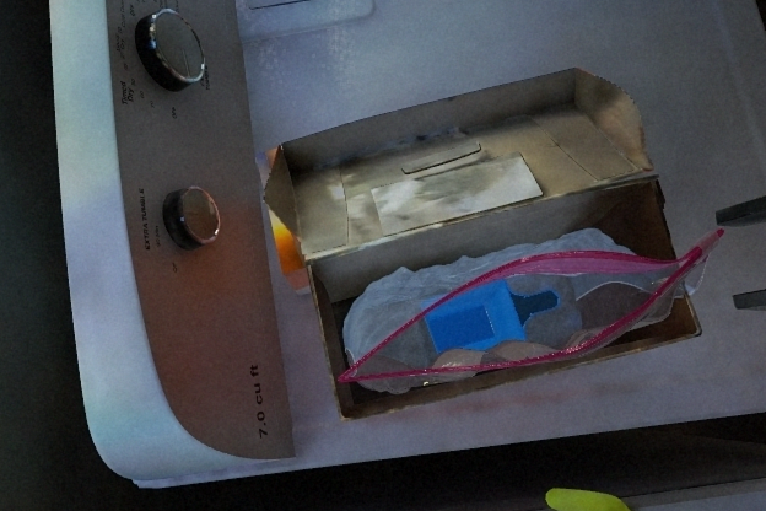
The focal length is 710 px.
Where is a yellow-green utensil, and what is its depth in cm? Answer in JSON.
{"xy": [588, 507], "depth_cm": 60.0}
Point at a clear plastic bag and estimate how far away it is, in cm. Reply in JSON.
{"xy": [584, 284], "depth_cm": 58.0}
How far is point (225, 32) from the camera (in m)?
0.714
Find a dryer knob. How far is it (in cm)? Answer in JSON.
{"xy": [188, 220], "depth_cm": 56.4}
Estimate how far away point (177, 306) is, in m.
0.557
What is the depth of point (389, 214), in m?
0.473
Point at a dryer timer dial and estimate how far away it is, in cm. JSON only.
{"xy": [178, 41], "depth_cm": 61.0}
